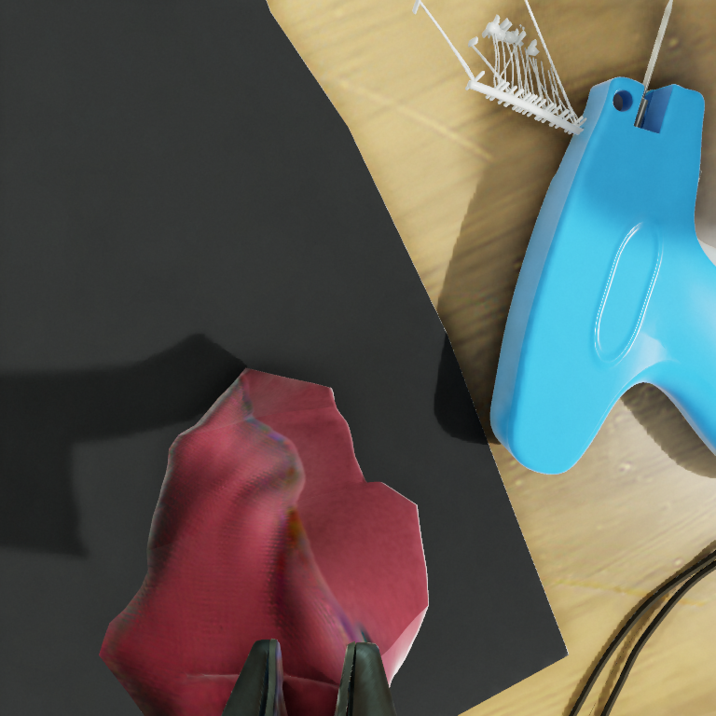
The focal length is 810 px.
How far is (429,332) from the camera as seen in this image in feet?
0.756

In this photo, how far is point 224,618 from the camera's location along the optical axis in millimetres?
138

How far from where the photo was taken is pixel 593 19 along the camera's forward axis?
0.220 meters

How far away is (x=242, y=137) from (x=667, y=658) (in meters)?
0.211

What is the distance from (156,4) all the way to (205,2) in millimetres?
12

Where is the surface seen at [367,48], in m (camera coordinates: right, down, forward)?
(0.003, -0.082, 0.216)

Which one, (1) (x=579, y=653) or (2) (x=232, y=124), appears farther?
(1) (x=579, y=653)

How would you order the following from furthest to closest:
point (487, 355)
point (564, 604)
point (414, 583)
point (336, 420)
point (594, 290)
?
point (564, 604) → point (487, 355) → point (594, 290) → point (336, 420) → point (414, 583)

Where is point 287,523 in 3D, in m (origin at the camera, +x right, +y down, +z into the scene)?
(-0.014, 0.032, 0.159)

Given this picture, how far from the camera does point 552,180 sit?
22.5 centimetres

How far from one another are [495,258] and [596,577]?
0.351ft

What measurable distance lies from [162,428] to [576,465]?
0.124 metres

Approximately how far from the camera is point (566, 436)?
218mm

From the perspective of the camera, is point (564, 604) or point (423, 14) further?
point (564, 604)

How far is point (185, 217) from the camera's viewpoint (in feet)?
0.709

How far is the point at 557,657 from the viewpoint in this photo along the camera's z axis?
0.258 meters

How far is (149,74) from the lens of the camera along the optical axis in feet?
0.681

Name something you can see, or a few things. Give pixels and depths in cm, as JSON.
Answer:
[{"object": "black lanyard", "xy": [585, 689], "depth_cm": 26.3}, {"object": "blue tagging gun", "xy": [615, 323], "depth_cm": 21.4}, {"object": "white plastic tag fasteners", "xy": [543, 113], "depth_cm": 20.8}]
